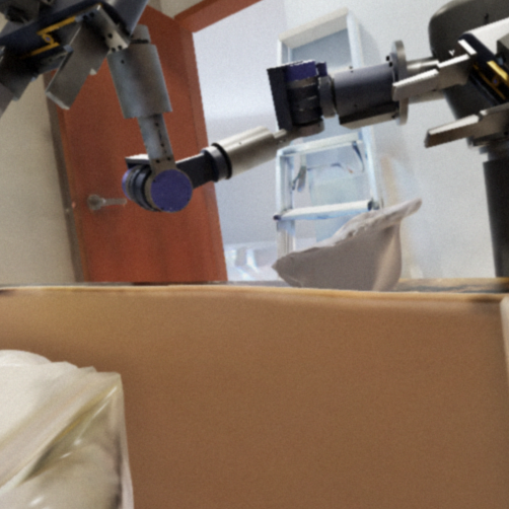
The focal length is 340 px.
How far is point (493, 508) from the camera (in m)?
0.064
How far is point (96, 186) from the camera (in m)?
1.341
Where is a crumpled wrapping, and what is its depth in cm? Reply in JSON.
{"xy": [329, 265], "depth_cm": 25.9}
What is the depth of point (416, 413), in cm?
6.8
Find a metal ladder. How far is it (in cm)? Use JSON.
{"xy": [283, 232], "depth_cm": 125.7}
